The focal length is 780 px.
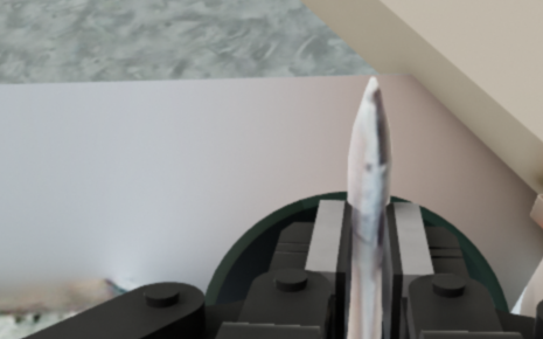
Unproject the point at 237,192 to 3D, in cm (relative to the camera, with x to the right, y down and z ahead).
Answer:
(-1.6, 1.1, 37.5)

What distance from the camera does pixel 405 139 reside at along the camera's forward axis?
38.5 centimetres

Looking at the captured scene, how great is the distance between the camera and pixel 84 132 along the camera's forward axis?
398 millimetres

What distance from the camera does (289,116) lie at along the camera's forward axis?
0.396 meters

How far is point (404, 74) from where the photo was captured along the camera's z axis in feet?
1.331

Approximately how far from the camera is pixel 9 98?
0.411 m

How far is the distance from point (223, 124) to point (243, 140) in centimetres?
1.4

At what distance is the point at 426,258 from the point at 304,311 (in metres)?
0.029

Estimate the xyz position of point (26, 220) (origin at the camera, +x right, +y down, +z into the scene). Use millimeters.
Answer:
(-114, 24, 373)

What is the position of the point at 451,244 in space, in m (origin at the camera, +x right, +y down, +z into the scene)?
(0.034, 0.014, 0.143)

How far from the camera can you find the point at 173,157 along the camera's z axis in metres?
0.387

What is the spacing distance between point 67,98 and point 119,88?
0.088 feet

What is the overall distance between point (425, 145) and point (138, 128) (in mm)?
144

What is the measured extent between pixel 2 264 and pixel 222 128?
0.395 feet

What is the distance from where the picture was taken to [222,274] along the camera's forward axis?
22.1 cm

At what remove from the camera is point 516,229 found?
35.6 centimetres

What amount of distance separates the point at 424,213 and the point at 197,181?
0.172m

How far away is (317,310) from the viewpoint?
0.358 ft
